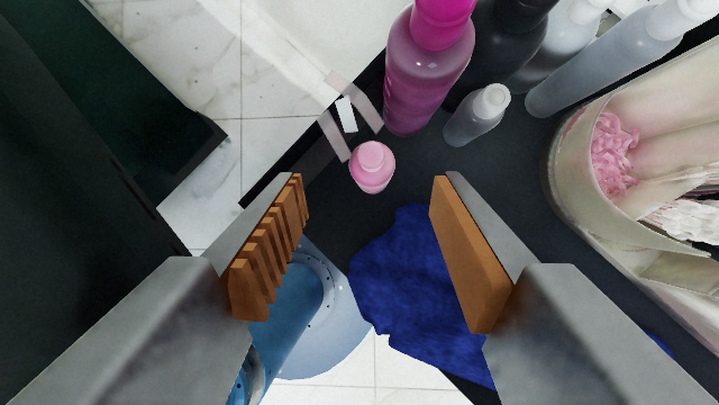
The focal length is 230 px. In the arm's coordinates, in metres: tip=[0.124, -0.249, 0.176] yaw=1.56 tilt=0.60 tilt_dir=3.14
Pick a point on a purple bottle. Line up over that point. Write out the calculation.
Purple bottle: at (409, 96)
Where the gripper would land: (372, 205)
Gap right in the picture: about 0.026 m
Gap up in the picture: about 0.073 m
Picture right, in the arm's axes = (cos(yaw), sin(yaw)) = (cos(1.56), sin(1.56)) = (0.011, 1.000)
Picture up, in the arm's axes = (-sin(yaw), cos(yaw)) = (-1.000, 0.011)
Move = gap right * picture right + gap up * picture up = 0.026 * (0.011, 1.000) + 0.073 * (-1.000, 0.011) = (-0.073, 0.027) m
Goal = tip + move = (0.124, -0.249) + (-0.073, 0.027) = (0.051, -0.222) m
Distance to move = sqrt((-0.073)^2 + 0.027^2) = 0.078 m
Already lined up (within 0.02 m)? 0.078 >= 0.02, so no
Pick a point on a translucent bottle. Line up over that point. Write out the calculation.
Translucent bottle: at (621, 46)
Where the gripper would land: (372, 205)
Gap right in the picture: about 0.163 m
Gap up in the picture: about 0.102 m
Picture right, in the arm's axes = (cos(yaw), sin(yaw)) = (cos(1.56), sin(1.56)) = (0.011, 1.000)
Picture up, in the arm's axes = (-sin(yaw), cos(yaw)) = (-1.000, 0.011)
Move = gap right * picture right + gap up * picture up = 0.163 * (0.011, 1.000) + 0.102 * (-1.000, 0.011) = (-0.100, 0.164) m
Goal = tip + move = (0.124, -0.249) + (-0.100, 0.164) = (0.024, -0.085) m
Distance to move = sqrt((-0.100)^2 + 0.164^2) = 0.192 m
Already lined up (within 0.02 m)? 0.192 >= 0.02, so no
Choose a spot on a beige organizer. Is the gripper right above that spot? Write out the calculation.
Beige organizer: at (680, 131)
Where the gripper would land: (372, 205)
Gap right in the picture: about 0.230 m
Gap up in the picture: about 0.054 m
Picture right, in the arm's axes = (cos(yaw), sin(yaw)) = (cos(1.56), sin(1.56)) = (0.011, 1.000)
Picture up, in the arm's axes = (-sin(yaw), cos(yaw)) = (-1.000, 0.011)
Move = gap right * picture right + gap up * picture up = 0.230 * (0.011, 1.000) + 0.054 * (-1.000, 0.011) = (-0.051, 0.231) m
Goal = tip + move = (0.124, -0.249) + (-0.051, 0.231) = (0.073, -0.018) m
Distance to move = sqrt((-0.051)^2 + 0.231^2) = 0.237 m
Lined up (within 0.02 m)? 0.237 >= 0.02, so no
